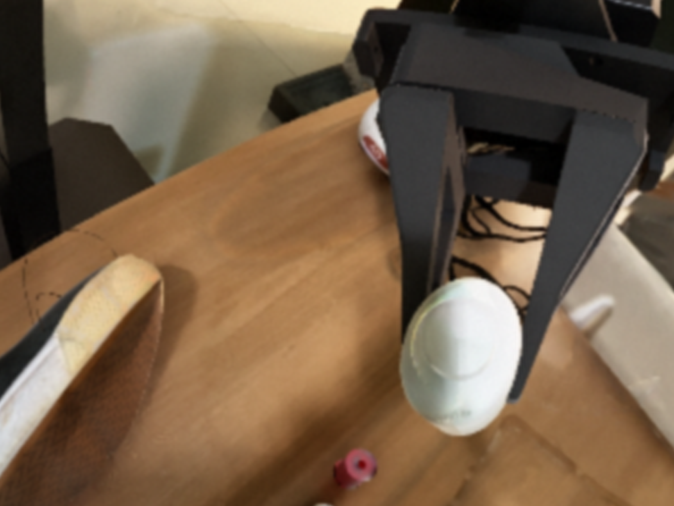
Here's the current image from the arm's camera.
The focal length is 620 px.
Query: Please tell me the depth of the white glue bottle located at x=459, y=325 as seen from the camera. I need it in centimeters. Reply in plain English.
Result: The camera is separated from the white glue bottle located at x=459, y=325 by 12.8 cm.
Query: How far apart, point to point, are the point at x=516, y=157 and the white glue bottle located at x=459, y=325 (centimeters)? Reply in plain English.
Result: As the crow flies, the point at x=516, y=157 to the white glue bottle located at x=459, y=325 is 9.3 cm.
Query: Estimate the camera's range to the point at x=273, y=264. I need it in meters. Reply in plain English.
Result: Along the camera's viewing axis, the point at x=273, y=264 is 0.386 m out.
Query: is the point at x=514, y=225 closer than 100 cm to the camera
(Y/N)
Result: Y.
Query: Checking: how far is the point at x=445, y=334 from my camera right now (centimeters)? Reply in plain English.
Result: In camera coordinates, the point at x=445, y=334 has a depth of 12.8 cm.
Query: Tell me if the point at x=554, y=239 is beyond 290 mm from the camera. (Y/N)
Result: N.
